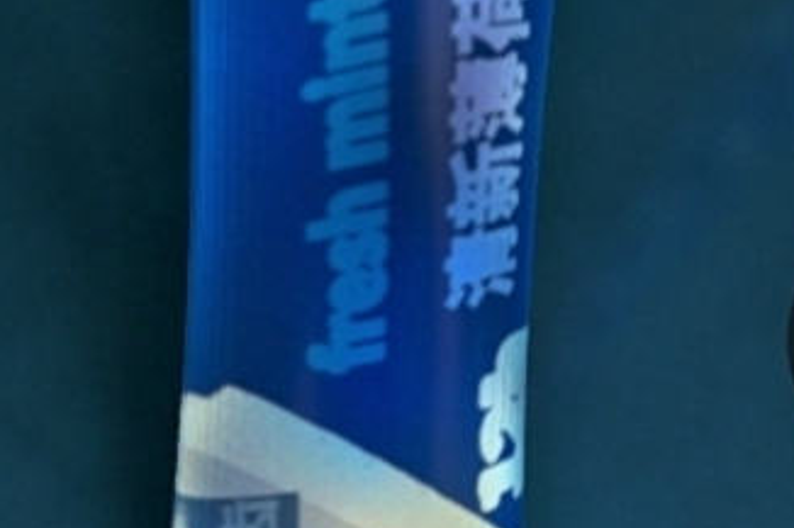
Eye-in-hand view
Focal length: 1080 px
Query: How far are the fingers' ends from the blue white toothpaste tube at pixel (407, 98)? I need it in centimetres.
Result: about 1.9 cm
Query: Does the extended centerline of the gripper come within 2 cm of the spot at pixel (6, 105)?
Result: no
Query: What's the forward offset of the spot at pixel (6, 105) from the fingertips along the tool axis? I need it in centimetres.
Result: about 4.8 cm
